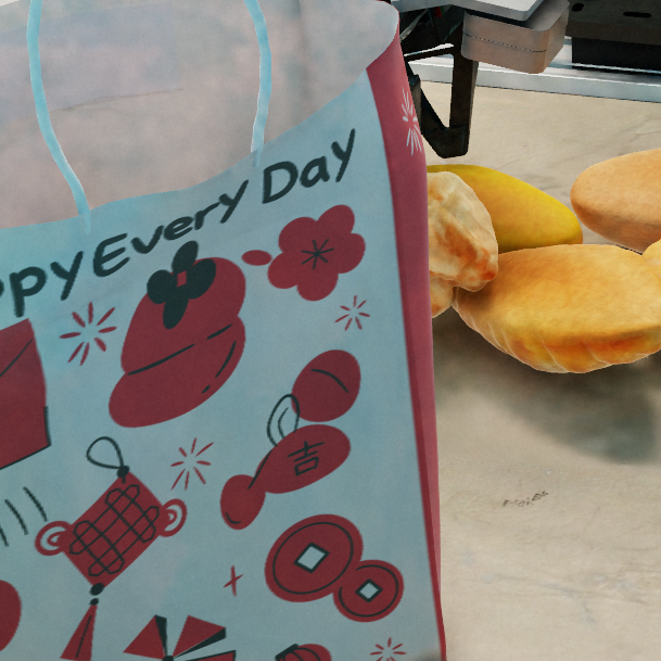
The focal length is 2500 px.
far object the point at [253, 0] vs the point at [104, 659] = point at [104, 659]
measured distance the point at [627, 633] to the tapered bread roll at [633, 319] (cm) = 16.2
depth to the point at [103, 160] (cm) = 98.2
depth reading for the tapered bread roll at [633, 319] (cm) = 110.5
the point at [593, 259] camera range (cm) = 115.0
